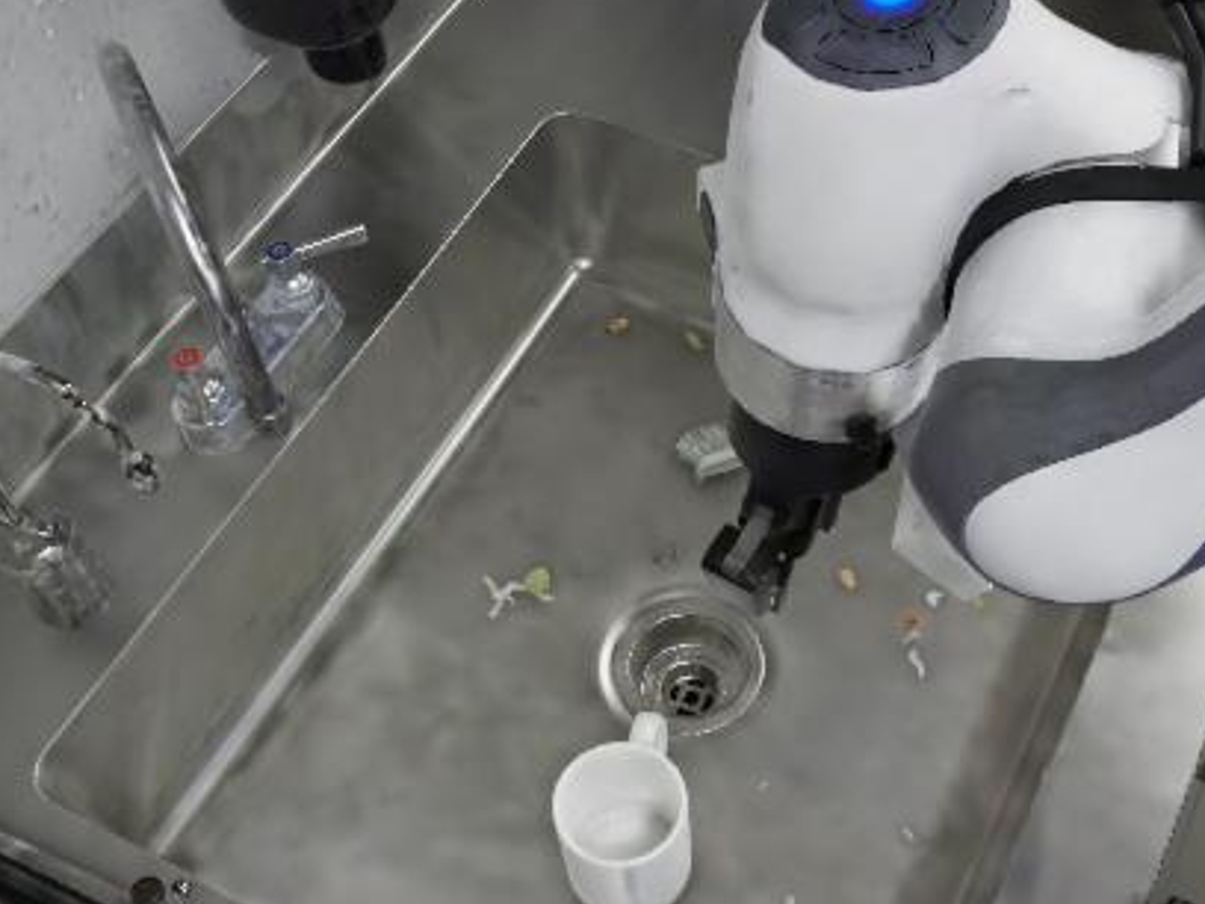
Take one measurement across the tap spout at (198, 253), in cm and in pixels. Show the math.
Physical size ≈ 20.5 cm
Edges: (105, 41), (280, 440)
Size in the image = √((280 - 105)² + (440 - 41)²) = 436 px
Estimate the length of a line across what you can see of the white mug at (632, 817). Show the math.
Physical size ≈ 8.2 cm
Edges: (558, 839), (688, 802)
Size in the image = √((688 - 558)² + (839 - 802)²) = 135 px
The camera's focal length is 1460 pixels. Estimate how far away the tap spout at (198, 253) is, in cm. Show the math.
Depth = focal length × physical size / size in the image = 1460 × 20.5 / 436 = 68.6 cm
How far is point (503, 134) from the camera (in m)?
1.116
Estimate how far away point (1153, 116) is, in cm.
43.6
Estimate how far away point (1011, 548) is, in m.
0.424
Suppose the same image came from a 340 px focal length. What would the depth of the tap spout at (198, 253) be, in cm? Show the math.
Depth = focal length × physical size / size in the image = 340 × 20.5 / 436 = 16.0 cm
